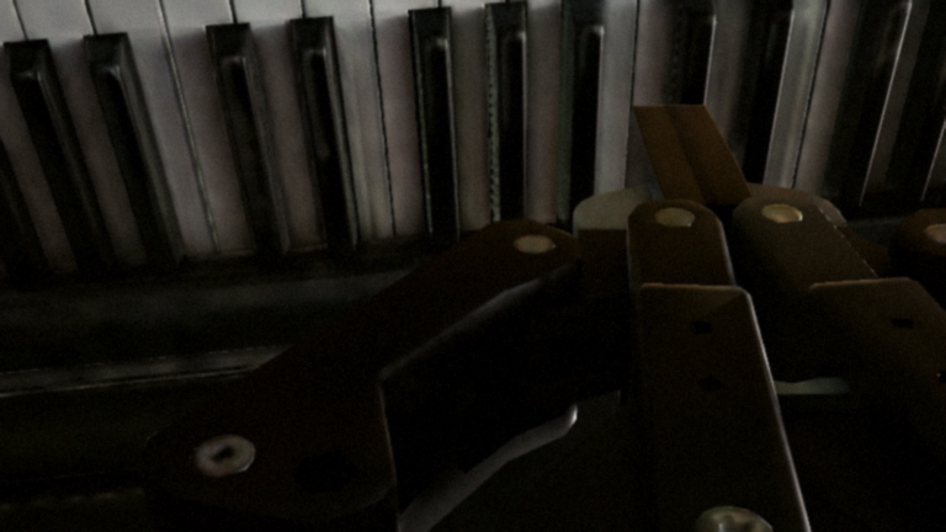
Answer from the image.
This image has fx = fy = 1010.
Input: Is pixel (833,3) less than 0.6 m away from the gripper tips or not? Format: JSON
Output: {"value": true}
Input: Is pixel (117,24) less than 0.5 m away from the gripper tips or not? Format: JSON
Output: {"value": true}
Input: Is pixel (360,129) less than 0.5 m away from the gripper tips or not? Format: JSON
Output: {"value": true}
